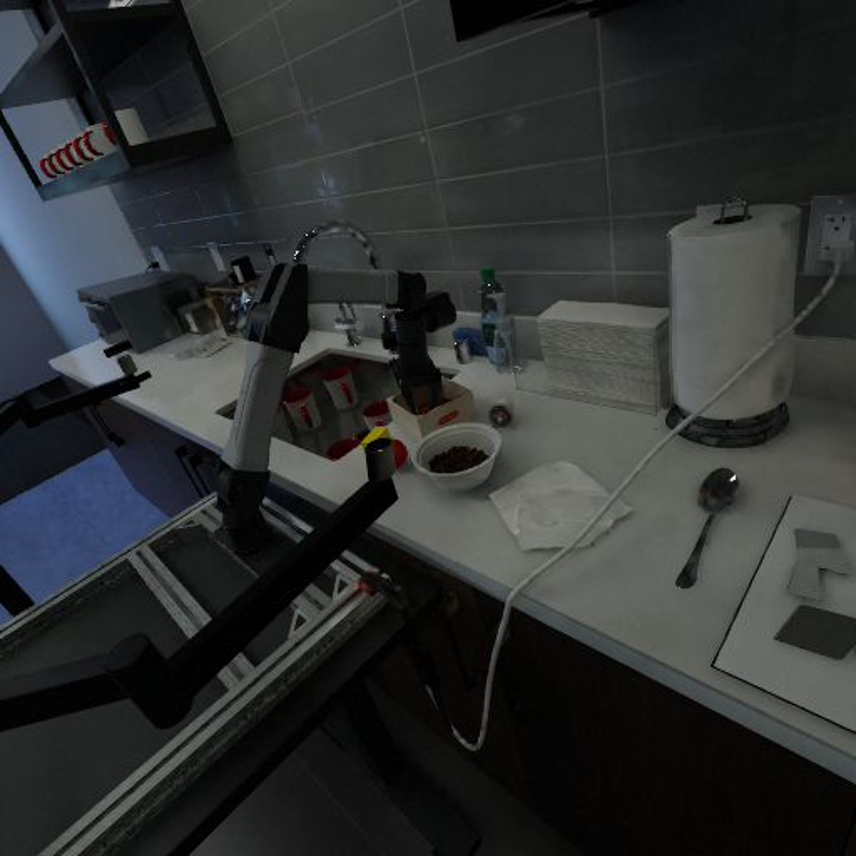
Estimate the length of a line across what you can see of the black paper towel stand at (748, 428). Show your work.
Actual size ≈ 15.3 cm
Edges: (689, 440), (789, 420)
Apparent size = √((789 - 689)² + (440 - 420)²) = 102 px
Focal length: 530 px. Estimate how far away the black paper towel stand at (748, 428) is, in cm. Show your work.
Depth = focal length · actual size / apparent size = 530 · 15.3 / 102 = 79.5 cm
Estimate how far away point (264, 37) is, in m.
1.32
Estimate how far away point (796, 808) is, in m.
0.55
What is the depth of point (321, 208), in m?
1.51
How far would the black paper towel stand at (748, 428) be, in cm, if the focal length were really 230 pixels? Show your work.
Depth = focal length · actual size / apparent size = 230 · 15.3 / 102 = 34.5 cm
